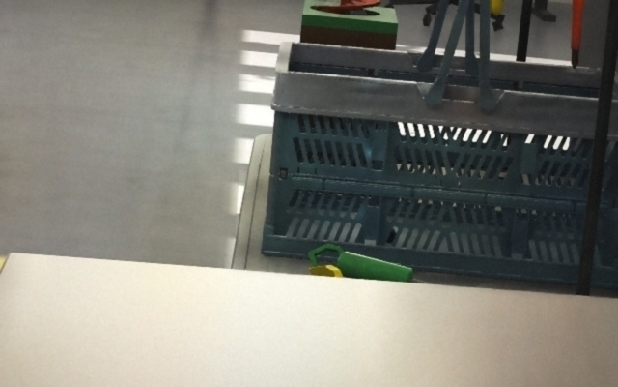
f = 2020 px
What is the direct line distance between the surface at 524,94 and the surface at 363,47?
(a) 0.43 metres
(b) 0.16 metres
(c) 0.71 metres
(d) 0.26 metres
d
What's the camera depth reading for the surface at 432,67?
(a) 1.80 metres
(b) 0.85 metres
a
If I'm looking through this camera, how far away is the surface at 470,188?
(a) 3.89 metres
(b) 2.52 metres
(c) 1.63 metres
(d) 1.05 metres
c
